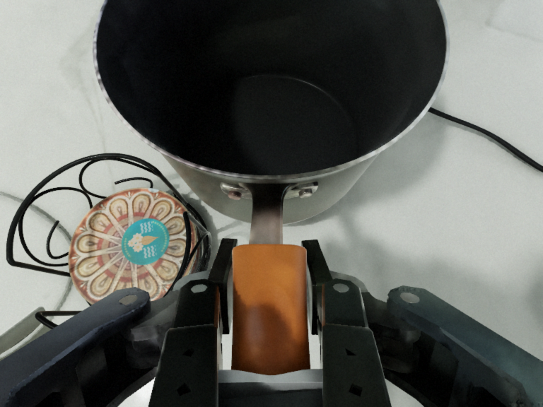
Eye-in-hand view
How far is the black wire basket at (20, 214) displaced sideways from the gripper fingers?
A) 164 mm right
B) 164 mm left
Answer:
B)
how far forward along the approach axis is the black wire basket at (20, 214) relative to the finger tips
A) 31 mm
B) 63 mm
Answer:
B)
The black power cable at (447, 116) — how much sideways and how much up or down to line up?
A) 172 mm right; 58 mm down
B) 172 mm right; 58 mm up
C) 172 mm left; 58 mm down
D) 172 mm left; 58 mm up
Answer:
B)
Suppose you drive the end effector forward by 300 mm. Would you still come up short of the black power cable at (447, 116)?
A) No
B) Yes
Answer:
A)
